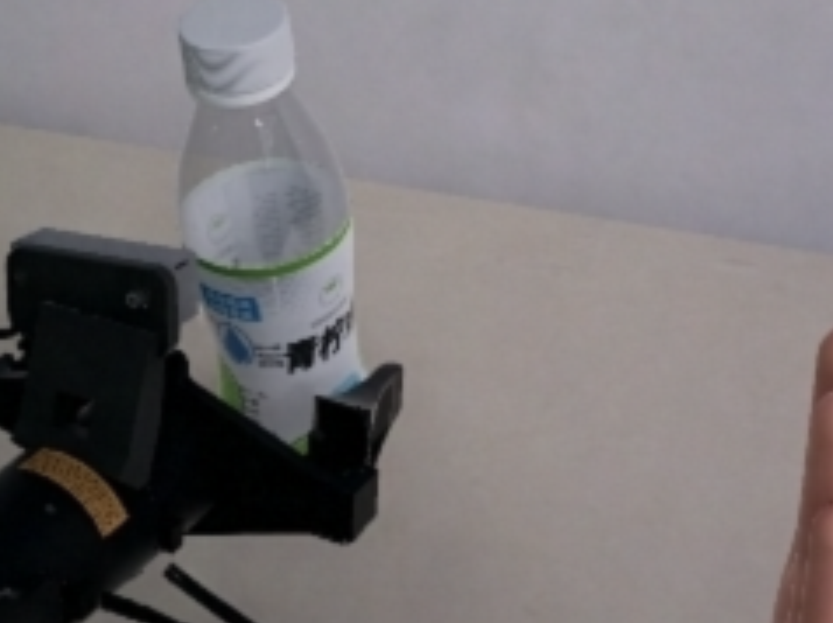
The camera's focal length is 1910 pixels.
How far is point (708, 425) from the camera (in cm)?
81.8
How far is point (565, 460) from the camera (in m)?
0.809
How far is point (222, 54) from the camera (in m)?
0.677
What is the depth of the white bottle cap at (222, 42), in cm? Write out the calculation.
True span ≈ 4.1 cm
Edge pixels: (179, 42), (293, 42)
Span in pixels = 293 − 179 = 114 px
Distance from the camera = focal length × true span / span in pixels = 1910 × 4.1 / 114 = 68.7 cm
